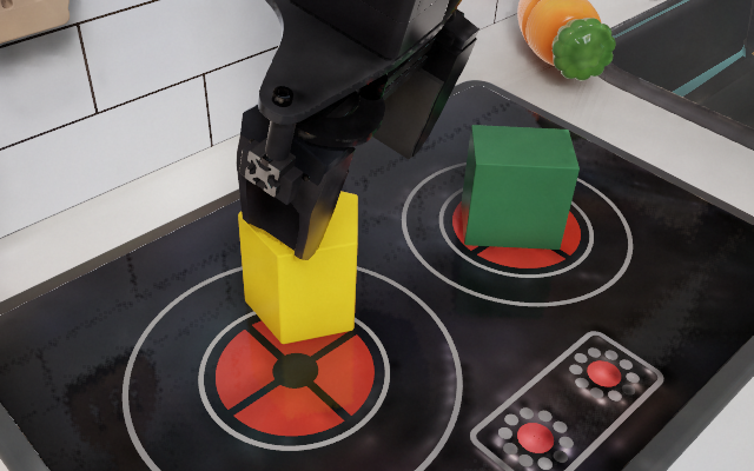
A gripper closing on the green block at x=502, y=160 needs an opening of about 4.2cm.
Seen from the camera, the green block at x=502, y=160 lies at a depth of 28.8cm.
